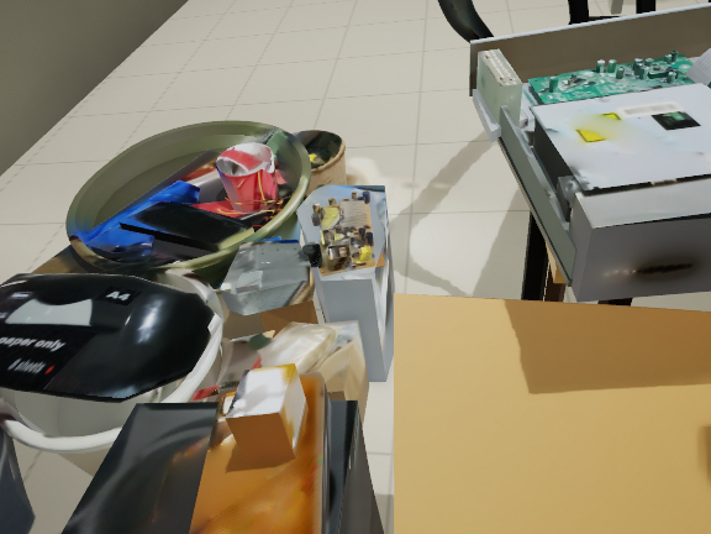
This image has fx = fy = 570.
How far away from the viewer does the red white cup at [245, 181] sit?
From the lens, the red white cup at [245, 181] is about 37.0 inches away.

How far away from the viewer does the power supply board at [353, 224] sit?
From the lens, the power supply board at [353, 224] is about 35.1 inches away.

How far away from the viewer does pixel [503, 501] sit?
From the lens, pixel [503, 501] is about 15.4 inches away.

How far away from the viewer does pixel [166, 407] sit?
From the lens, pixel [166, 407] is about 18.9 inches away.

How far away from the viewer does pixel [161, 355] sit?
From the lens, pixel [161, 355] is about 25.9 inches away.

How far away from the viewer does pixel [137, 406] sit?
From the lens, pixel [137, 406] is about 19.1 inches away.

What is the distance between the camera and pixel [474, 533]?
Relative to the camera, pixel [474, 533] sits at a depth of 14.9 inches.

